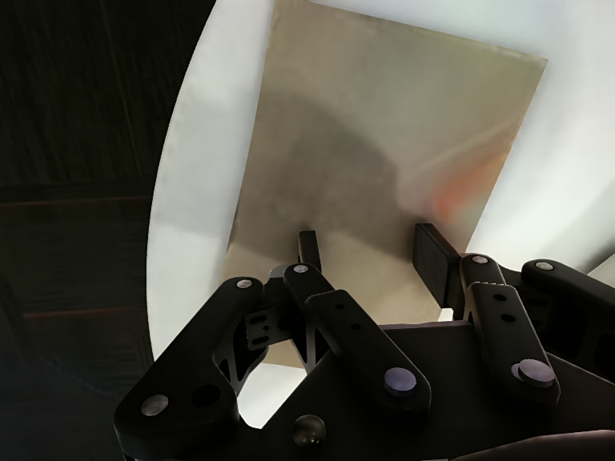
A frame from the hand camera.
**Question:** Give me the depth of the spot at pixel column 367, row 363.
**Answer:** 76 millimeters.

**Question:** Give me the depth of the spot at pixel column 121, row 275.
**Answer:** 988 millimeters.

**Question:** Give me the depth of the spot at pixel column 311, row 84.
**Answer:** 142 millimeters.

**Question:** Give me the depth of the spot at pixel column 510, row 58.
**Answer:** 140 millimeters.

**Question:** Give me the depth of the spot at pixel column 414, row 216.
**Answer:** 165 millimeters.

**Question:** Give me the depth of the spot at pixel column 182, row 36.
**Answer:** 778 millimeters.

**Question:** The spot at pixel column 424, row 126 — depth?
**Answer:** 150 millimeters.

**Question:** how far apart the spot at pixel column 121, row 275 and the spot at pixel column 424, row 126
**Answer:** 1013 millimeters.

